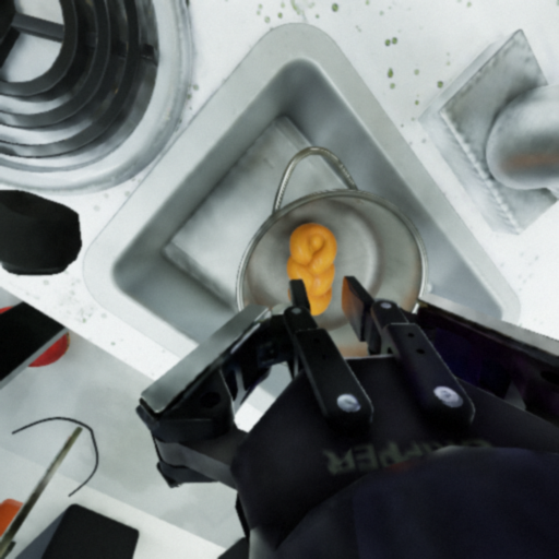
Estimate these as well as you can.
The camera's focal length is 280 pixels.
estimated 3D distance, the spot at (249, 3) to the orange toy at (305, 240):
13 centimetres
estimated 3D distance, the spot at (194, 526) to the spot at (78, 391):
70 centimetres
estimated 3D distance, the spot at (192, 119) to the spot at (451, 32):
14 centimetres
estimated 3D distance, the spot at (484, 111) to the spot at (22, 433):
122 centimetres
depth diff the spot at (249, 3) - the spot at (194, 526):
-92 centimetres
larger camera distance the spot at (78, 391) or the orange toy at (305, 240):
The spot at (78, 391)
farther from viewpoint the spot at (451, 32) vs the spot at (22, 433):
The spot at (22, 433)
